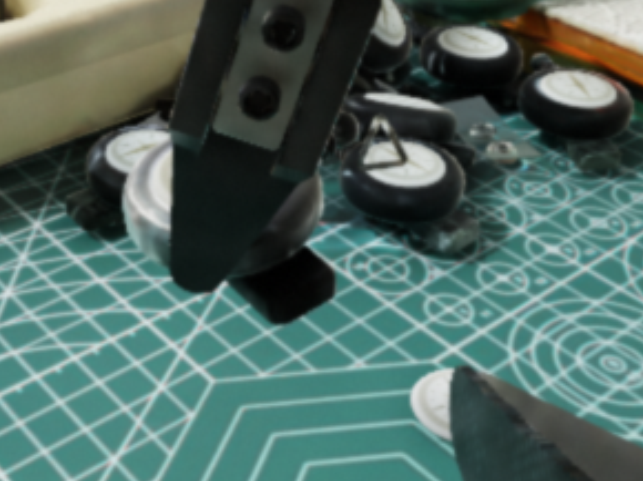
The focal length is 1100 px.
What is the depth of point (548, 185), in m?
0.31
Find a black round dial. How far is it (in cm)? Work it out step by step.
Location: (584, 125)
Edge pixels: (518, 95), (621, 132)
Apparent span = √((621 − 518)² + (132 − 95)²) = 109 px
Real span ≈ 3.1 cm
Depth = focal length × real span ÷ apparent span = 1100 × 3.1 ÷ 109 = 31.3 cm
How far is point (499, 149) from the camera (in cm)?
31.7
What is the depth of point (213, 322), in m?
0.26
